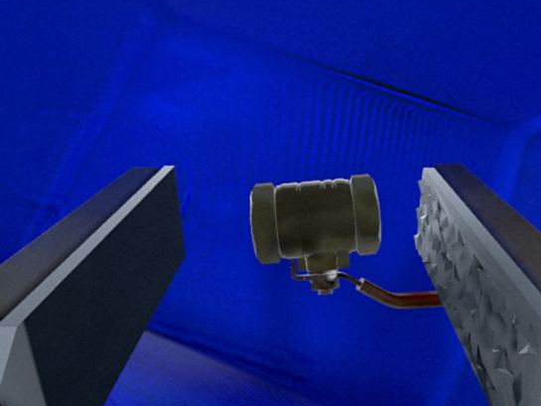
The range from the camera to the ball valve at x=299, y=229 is 17 centimetres.
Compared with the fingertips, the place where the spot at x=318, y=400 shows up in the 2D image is lower.
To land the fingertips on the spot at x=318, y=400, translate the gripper 0 centimetres to the right, 10 centimetres down and 6 centimetres forward.
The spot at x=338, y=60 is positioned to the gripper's right.
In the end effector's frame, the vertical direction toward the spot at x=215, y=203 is down.
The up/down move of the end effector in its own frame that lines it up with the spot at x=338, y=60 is 2 centimetres up.
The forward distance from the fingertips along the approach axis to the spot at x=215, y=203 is 11 centimetres.
